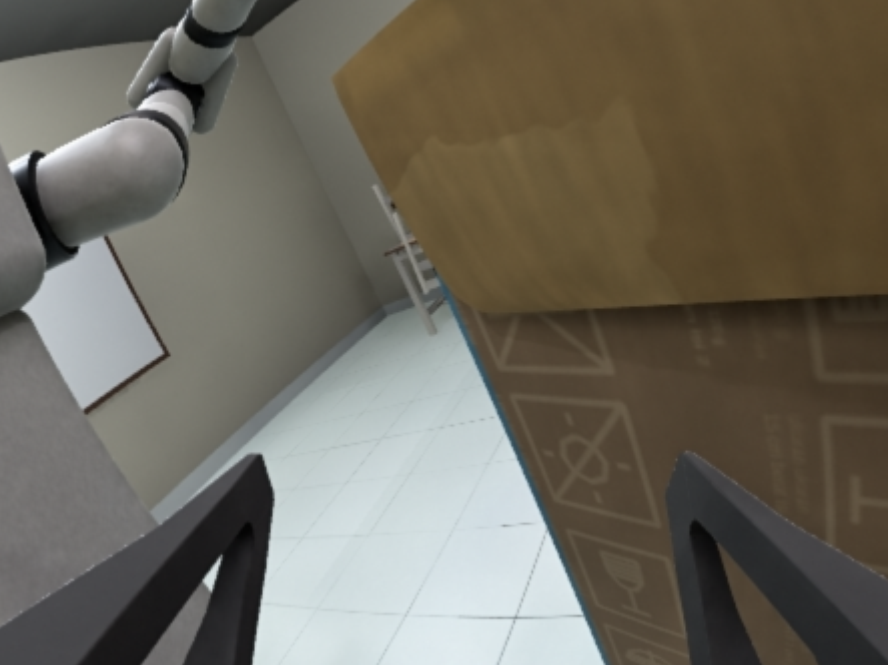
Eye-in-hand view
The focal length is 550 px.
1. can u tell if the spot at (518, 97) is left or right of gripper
Right.
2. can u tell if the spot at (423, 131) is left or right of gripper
Left.
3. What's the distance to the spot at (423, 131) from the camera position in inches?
6.7 inches.
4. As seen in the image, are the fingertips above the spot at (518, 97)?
No.
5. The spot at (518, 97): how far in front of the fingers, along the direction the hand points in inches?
3.0 inches.
